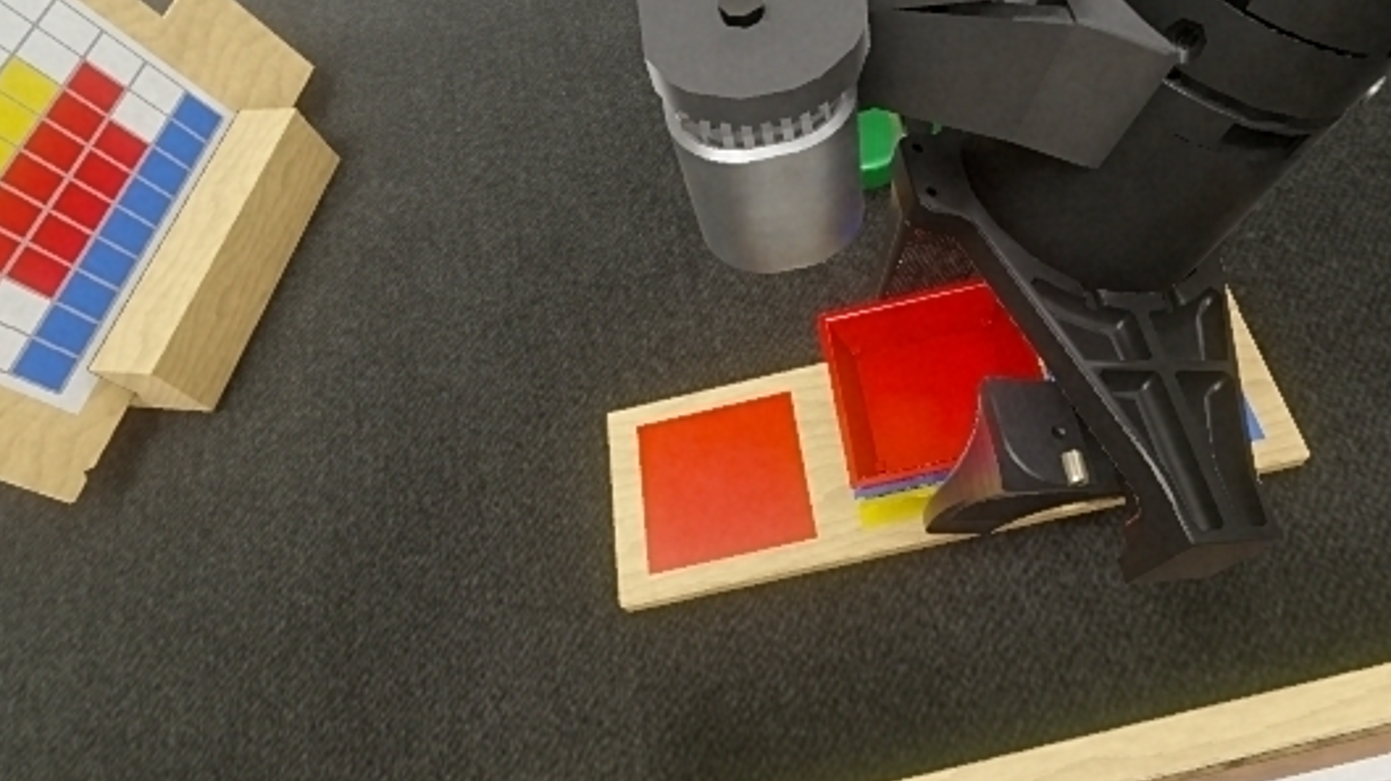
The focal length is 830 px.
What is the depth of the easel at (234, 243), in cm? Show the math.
Actual size: about 13.5 cm
Opposite edges: (138, 407), (306, 121)
Size in pixels = sqrt((306 - 138)^2 + (407 - 121)^2) = 332 px
Distance = focal length * actual size / size in pixels = 830 * 13.5 / 332 = 33.8 cm
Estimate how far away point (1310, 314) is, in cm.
27.1
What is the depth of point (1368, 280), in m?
0.273
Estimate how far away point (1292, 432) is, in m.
0.246
